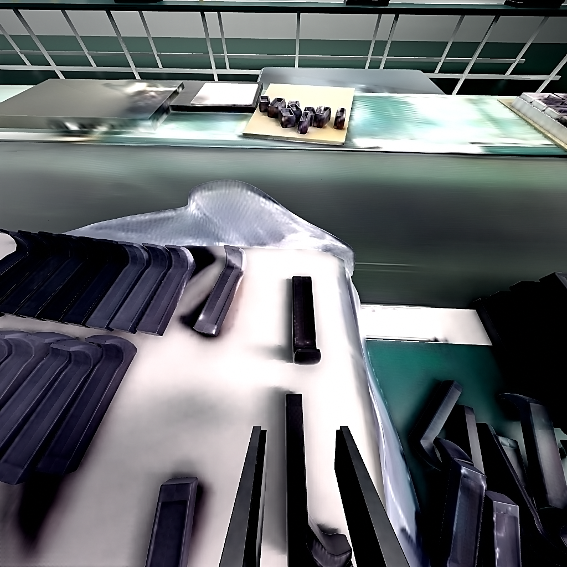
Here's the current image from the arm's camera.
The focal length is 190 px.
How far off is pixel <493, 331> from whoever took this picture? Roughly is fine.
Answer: That's 29 cm.
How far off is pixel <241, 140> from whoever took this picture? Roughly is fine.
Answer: That's 59 cm.
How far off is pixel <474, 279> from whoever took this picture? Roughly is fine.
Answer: That's 35 cm.
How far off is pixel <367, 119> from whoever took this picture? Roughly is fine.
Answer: That's 67 cm.
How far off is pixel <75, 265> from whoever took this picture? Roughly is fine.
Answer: That's 23 cm.
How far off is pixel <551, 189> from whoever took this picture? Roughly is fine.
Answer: That's 49 cm.
